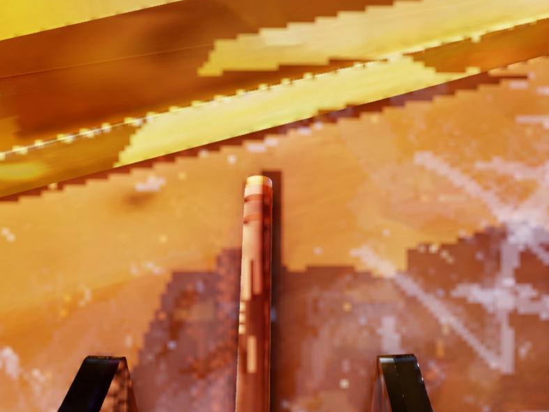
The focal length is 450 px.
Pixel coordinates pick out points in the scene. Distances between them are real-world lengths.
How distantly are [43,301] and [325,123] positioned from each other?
96 millimetres

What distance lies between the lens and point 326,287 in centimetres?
12.4

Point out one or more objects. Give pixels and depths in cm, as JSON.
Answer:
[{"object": "crayon", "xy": [250, 399], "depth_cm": 10.7}]

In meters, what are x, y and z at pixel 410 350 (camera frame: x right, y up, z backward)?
(0.035, -0.037, -0.117)

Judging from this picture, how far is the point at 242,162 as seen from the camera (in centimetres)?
14.0

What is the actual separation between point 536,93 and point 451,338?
8.8cm

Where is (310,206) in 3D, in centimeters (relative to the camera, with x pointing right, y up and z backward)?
(1.1, 0.0, -13.3)

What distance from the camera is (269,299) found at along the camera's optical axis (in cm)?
11.8

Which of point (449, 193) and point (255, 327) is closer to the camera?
point (255, 327)

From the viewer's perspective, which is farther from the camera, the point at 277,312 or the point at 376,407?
the point at 277,312

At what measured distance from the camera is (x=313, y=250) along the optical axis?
128 millimetres

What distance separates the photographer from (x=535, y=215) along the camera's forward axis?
13.0 centimetres

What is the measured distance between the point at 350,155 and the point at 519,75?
0.222 feet

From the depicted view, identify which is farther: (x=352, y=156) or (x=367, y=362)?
(x=352, y=156)

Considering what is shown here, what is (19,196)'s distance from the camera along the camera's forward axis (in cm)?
13.7

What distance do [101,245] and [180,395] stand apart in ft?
0.153

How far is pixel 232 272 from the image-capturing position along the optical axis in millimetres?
127

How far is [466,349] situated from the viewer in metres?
0.117
